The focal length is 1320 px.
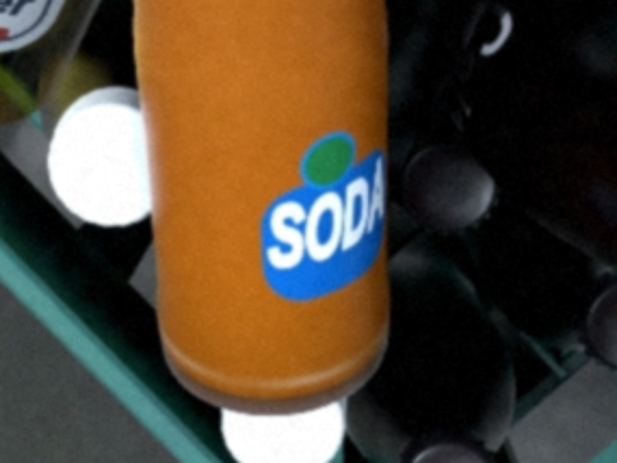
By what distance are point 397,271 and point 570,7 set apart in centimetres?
20.0

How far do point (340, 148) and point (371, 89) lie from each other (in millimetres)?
13

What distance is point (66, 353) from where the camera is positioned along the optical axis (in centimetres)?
61.0

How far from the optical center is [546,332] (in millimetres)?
419

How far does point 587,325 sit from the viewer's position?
36.5cm

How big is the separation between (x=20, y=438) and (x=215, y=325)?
1.163ft

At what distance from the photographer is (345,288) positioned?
28.9cm

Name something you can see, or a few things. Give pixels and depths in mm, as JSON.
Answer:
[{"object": "orange drink bottle", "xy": [295, 278], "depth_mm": 281}]

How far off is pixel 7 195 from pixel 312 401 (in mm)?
117

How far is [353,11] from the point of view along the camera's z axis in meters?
0.252

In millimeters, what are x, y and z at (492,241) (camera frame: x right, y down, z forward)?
(61, 3, 438)

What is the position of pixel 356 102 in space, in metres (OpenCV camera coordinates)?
(0.009, -0.026, 0.263)

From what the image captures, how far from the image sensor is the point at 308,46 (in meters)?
0.249

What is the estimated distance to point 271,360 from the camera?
0.293 meters

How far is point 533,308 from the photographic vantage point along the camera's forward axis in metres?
0.414
